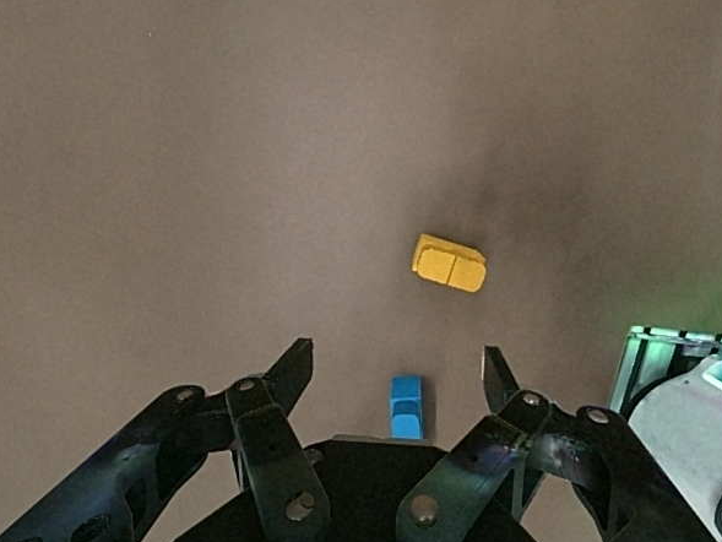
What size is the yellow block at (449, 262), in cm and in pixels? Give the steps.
Physical span ≈ 7.3 cm
Opposite edges: (414, 252), (485, 274)
Span in pixels = sqrt((485 - 414)^2 + (274 - 252)^2) = 74 px
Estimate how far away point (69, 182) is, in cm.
30.9
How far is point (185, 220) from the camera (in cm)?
31.4
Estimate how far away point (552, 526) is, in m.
0.375
